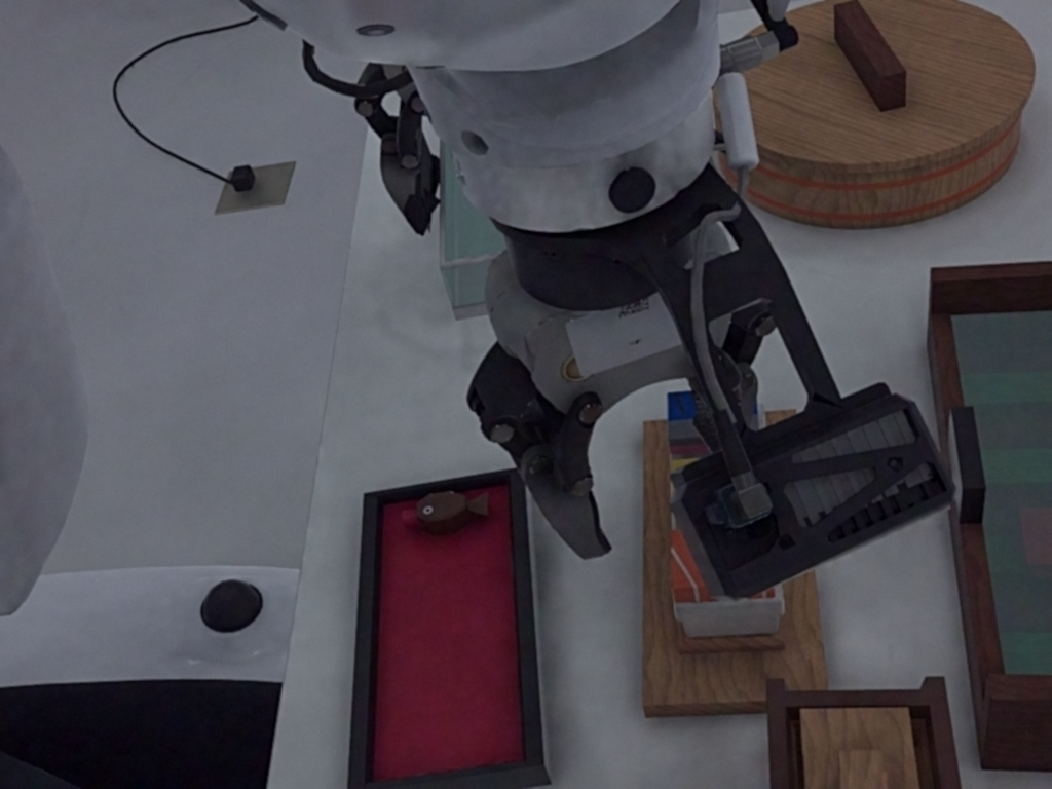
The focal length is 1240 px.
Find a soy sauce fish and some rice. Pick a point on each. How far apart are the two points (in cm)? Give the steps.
Soy sauce fish: at (445, 519), depth ≈ 56.0 cm
Rice: at (725, 620), depth ≈ 48.6 cm
Gap across the image ≈ 11.9 cm
Depth gap = 56.0 − 48.6 = 7.4 cm
Distance = √(gap across the image² + depth gap²) = √(11.9² + 7.4²) = 14.0 cm
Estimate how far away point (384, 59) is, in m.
0.202
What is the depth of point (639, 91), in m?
0.312
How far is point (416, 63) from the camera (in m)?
0.220
